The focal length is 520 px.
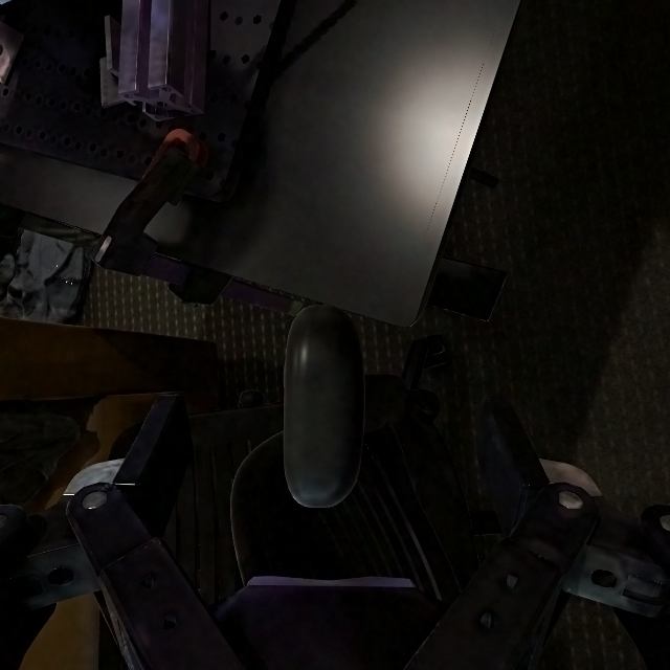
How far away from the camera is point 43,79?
1.276 feet

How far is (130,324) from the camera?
1.287 meters

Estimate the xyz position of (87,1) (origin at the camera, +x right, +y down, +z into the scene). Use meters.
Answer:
(-0.180, -0.242, 0.379)

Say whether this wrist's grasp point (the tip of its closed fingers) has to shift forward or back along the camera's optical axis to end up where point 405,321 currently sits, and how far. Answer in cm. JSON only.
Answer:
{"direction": "forward", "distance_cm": 12.9}

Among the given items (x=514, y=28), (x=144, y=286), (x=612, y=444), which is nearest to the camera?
(x=514, y=28)

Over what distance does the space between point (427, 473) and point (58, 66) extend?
49.1 cm

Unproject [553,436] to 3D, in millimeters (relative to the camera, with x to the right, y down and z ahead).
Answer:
(394, 182, 942)

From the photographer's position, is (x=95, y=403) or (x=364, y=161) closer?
(x=364, y=161)

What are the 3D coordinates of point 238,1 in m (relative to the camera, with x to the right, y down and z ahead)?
(-0.062, -0.214, 0.335)

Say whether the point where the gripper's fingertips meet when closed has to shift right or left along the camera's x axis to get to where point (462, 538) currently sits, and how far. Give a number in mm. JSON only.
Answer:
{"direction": "right", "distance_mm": 131}

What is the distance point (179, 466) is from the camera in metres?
0.146

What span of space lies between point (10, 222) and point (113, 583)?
0.526 metres

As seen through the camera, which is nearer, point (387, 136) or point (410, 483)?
point (387, 136)

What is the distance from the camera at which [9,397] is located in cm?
63.5

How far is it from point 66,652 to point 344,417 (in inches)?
32.53

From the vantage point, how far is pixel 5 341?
62.9cm

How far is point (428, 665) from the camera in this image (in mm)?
76

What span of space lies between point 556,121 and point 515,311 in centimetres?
36.3

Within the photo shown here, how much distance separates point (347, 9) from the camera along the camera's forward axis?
12.68 inches

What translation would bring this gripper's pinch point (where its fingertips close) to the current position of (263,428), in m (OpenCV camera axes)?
(-0.084, 0.091, 0.446)

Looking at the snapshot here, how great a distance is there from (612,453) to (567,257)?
357 millimetres

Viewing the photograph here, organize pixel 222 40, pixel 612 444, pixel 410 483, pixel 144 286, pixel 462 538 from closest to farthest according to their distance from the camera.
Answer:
1. pixel 222 40
2. pixel 410 483
3. pixel 462 538
4. pixel 612 444
5. pixel 144 286

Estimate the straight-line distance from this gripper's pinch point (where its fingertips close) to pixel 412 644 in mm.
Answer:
88

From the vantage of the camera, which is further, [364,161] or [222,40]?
[222,40]

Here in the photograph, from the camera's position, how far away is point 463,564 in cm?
53.3

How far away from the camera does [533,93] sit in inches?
39.19

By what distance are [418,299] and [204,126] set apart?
17.9cm
